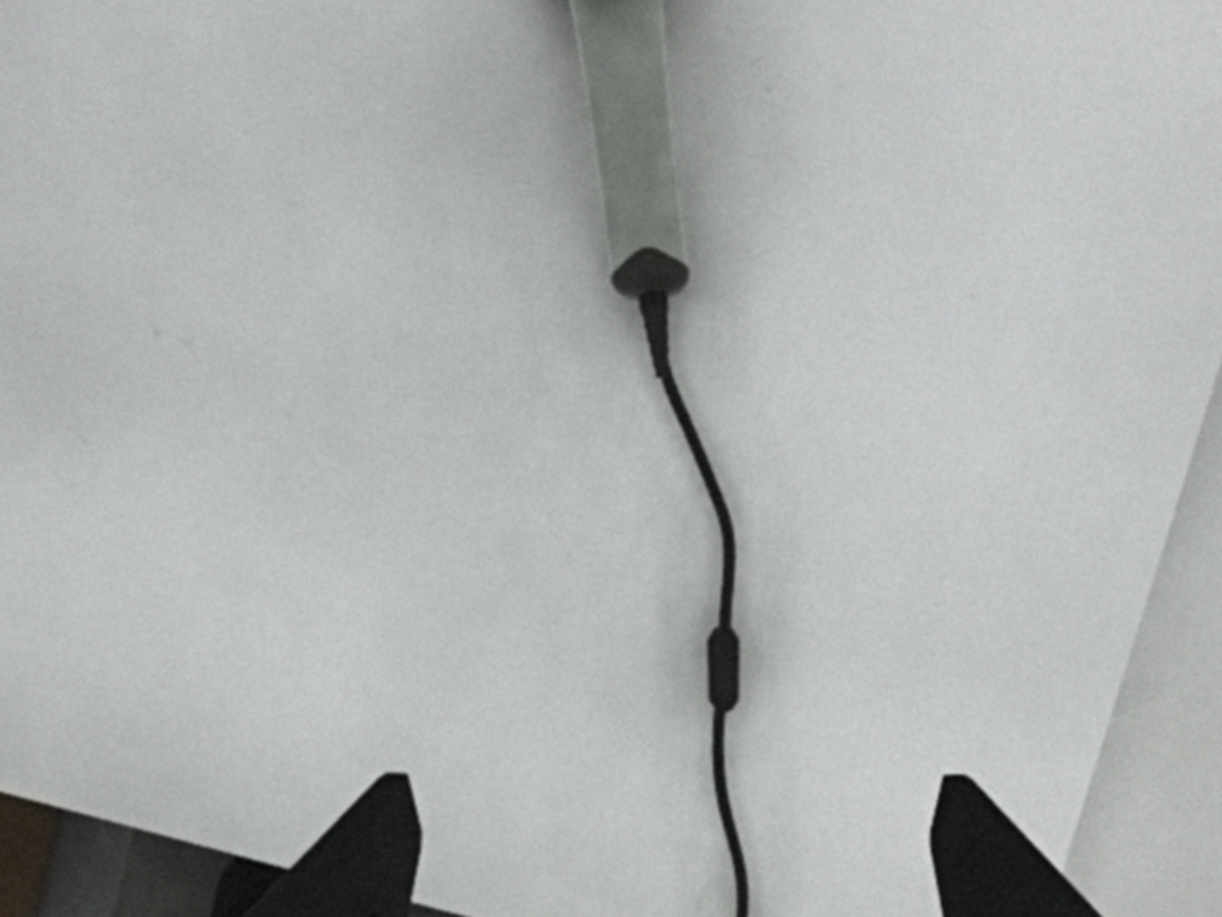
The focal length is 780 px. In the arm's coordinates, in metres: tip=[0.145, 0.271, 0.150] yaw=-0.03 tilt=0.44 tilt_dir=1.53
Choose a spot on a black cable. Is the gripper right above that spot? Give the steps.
Black cable: at (721, 639)
Where the gripper would land: (679, 520)
Offset right in the image ≈ 0.016 m
Offset up in the image ≈ -0.042 m
Image right, in the arm's axes = (cos(yaw), sin(yaw)) = (cos(-0.03), sin(-0.03)) = (1.000, -0.030)
Image up, in the arm's axes = (-sin(yaw), cos(yaw)) = (0.030, 1.000)
Move = offset right × image right + offset up × image up = 0.016 × (1.000, -0.030) + (-0.042) × (0.030, 1.000) = (0.015, -0.042) m
New position = tip + move = (0.145, 0.271) + (0.015, -0.042) = (0.160, 0.229) m
Distance to move = √(0.015² + (-0.042)²) = 0.045 m
Lined up (within 0.02 m)? 0.045 ≥ 0.02, so no
